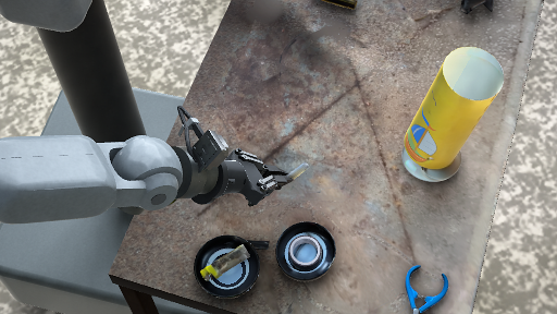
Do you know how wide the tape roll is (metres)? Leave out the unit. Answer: 0.05
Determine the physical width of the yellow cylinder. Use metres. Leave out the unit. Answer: 0.09
